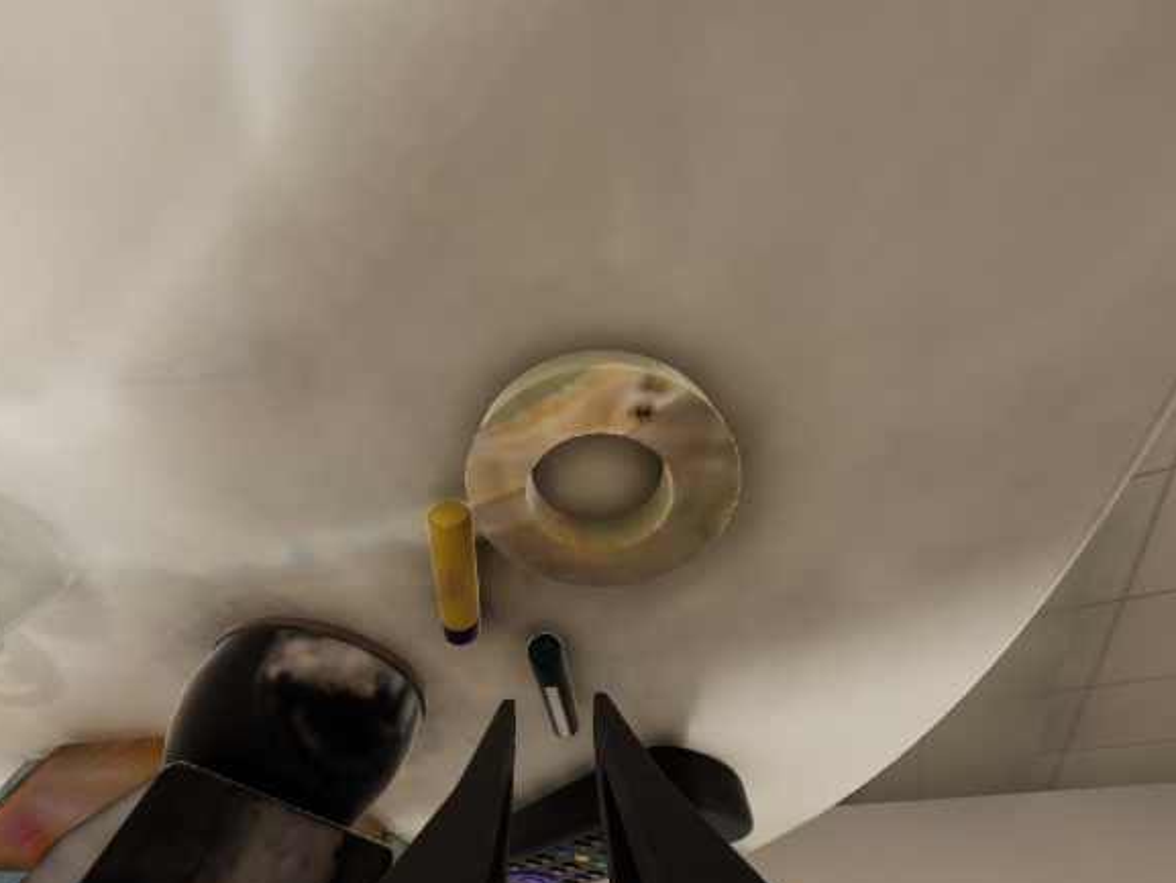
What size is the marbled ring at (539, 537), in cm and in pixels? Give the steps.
Real size ≈ 4.8 cm
Opposite edges: (467, 469), (739, 469)
Size in pixels = 739 - 467 = 272 px
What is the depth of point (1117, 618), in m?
1.067
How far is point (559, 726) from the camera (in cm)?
11.7
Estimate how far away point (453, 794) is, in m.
0.068
